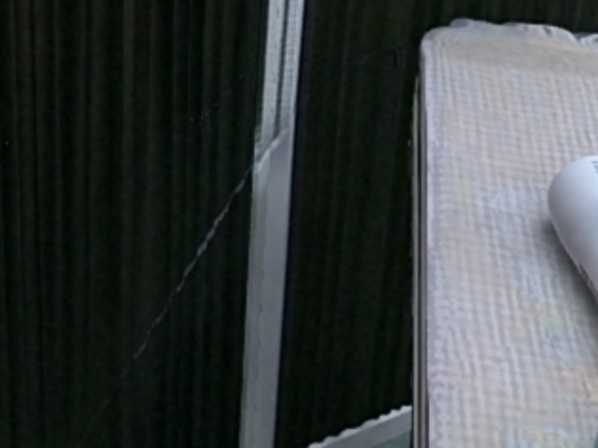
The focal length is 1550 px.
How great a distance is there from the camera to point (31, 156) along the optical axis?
1.10 meters

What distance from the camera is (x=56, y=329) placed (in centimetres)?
122.3

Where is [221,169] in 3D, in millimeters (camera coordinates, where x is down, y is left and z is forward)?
(-48, 70, 1396)

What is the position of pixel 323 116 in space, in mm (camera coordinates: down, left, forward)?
(-103, -24, 1487)

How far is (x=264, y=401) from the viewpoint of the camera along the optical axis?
1.65 m

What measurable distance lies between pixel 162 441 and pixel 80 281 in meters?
0.30

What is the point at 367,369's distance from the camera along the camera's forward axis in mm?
1736

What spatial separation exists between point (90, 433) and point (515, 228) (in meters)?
0.45

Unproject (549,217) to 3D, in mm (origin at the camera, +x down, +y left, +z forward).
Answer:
(-5, -180, 1109)

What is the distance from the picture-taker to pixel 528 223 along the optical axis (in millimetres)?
1101

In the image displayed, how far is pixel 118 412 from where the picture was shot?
1376 millimetres

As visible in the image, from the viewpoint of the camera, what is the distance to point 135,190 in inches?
49.94

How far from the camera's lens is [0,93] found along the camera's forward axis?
1.05 m

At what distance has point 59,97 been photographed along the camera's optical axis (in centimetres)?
111.7
